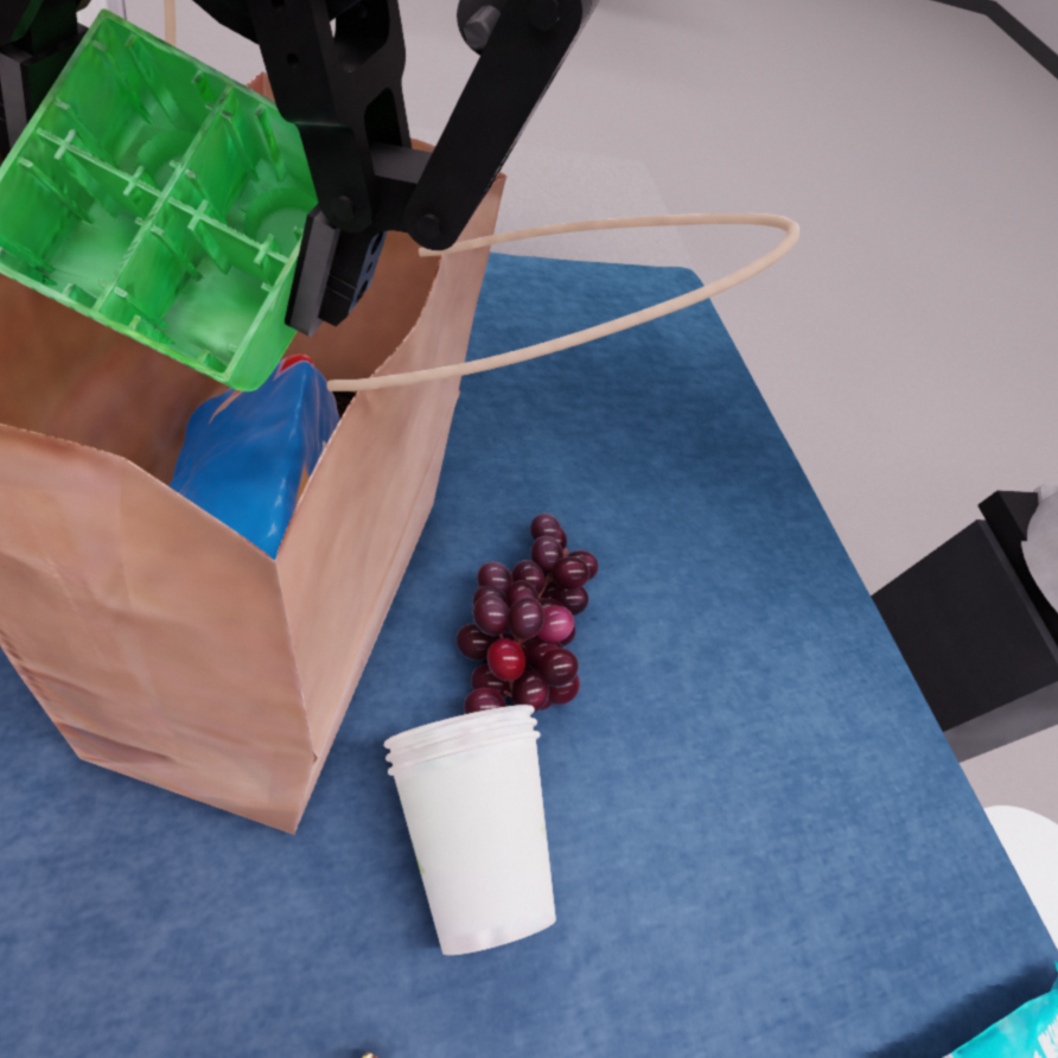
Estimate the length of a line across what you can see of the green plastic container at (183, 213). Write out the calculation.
Real span ≈ 6.4 cm
Edge pixels: (26, 126), (294, 274)
Span in the image = √((294 - 26)² + (274 - 126)²) = 306 px
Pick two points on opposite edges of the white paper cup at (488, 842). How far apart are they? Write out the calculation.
Real span ≈ 6.0 cm
Edge pixels: (417, 862), (545, 827)
Span in the image = √((545 - 417)² + (862 - 827)²) = 133 px
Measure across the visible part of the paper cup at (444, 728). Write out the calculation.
Real span ≈ 7.3 cm
Edge pixels: (384, 744), (532, 706)
Span in the image = √((532 - 384)² + (744 - 706)²) = 153 px
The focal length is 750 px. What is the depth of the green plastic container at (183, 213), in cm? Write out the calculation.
Distance from the camera = focal length × real span / span in the image = 750 × 6.4 / 306 = 15.7 cm
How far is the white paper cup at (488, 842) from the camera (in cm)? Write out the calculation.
Distance from the camera = focal length × real span / span in the image = 750 × 6.0 / 133 = 33.8 cm
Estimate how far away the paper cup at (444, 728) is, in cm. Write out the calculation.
Distance from the camera = focal length × real span / span in the image = 750 × 7.3 / 153 = 35.8 cm
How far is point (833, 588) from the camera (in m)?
0.555
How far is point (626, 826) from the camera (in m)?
0.411
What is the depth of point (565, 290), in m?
0.678
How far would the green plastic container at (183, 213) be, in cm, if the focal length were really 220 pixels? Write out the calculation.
Distance from the camera = focal length × real span / span in the image = 220 × 6.4 / 306 = 4.6 cm
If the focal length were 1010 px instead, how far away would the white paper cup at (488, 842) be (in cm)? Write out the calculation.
Distance from the camera = focal length × real span / span in the image = 1010 × 6.0 / 133 = 45.6 cm
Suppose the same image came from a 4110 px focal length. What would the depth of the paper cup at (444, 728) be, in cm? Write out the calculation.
Distance from the camera = focal length × real span / span in the image = 4110 × 7.3 / 153 = 196.1 cm
